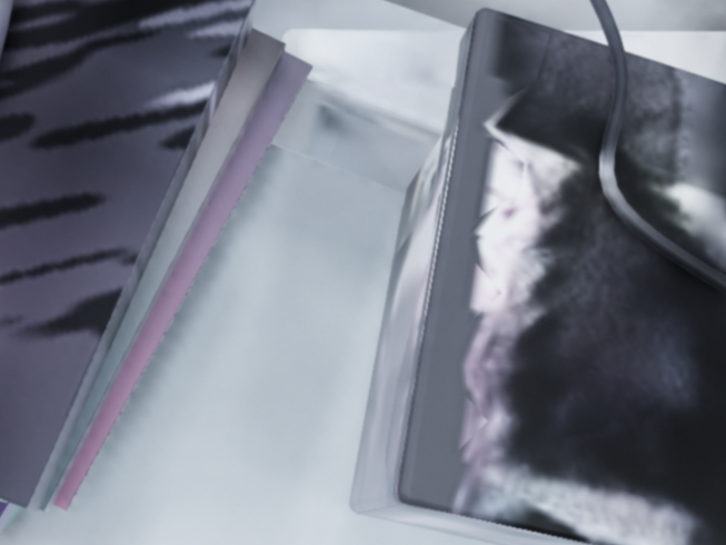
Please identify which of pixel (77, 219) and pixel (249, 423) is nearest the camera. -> Pixel (77, 219), I think.
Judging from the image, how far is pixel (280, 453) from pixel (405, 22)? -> Straight line: 279 mm.
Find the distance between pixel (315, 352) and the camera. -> Its depth is about 557 mm.
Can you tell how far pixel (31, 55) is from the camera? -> I'd estimate 393 mm.
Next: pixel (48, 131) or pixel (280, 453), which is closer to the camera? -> It looks like pixel (48, 131) is nearer.
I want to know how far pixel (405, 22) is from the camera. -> I'd say 624 mm.
